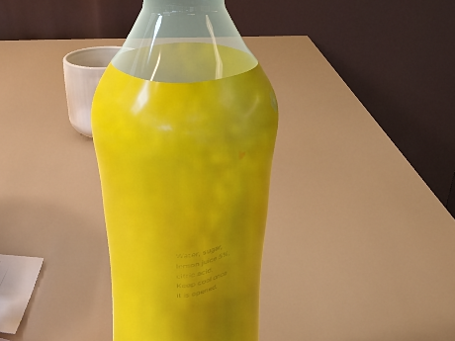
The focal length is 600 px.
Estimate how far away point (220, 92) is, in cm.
19.4
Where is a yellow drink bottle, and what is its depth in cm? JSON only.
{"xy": [182, 48], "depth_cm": 19.2}
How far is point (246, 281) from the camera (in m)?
0.242
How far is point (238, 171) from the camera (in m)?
0.204
